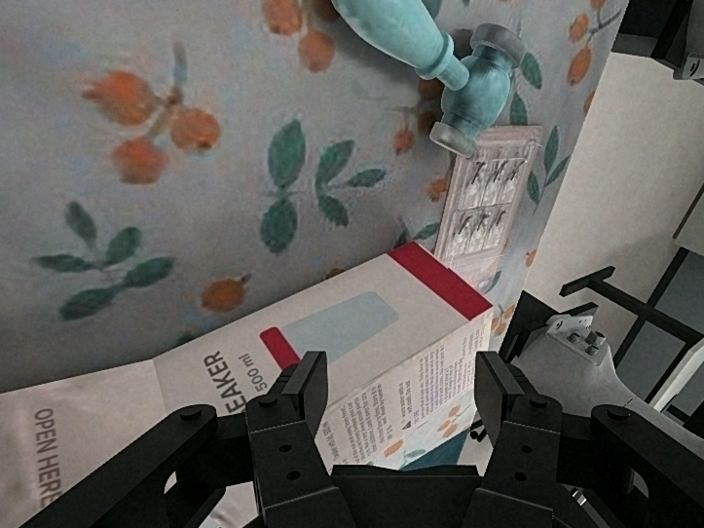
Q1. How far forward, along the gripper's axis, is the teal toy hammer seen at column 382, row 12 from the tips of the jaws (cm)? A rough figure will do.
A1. About 7 centimeters.

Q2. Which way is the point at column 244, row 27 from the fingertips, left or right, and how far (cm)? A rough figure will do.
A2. Left by 7 centimeters.

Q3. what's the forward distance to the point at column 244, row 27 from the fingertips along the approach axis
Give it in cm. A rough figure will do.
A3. About 6 centimeters.

